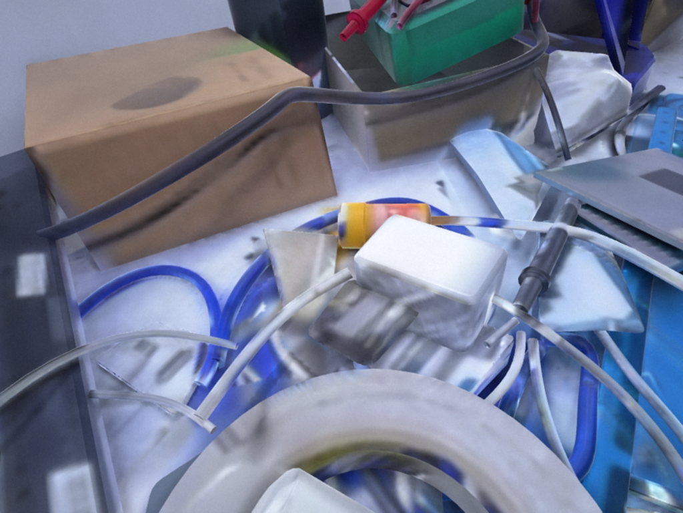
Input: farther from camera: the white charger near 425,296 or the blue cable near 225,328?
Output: the blue cable
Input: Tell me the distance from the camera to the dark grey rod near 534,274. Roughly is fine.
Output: 15 centimetres
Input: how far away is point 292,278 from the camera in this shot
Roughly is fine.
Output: 20 centimetres
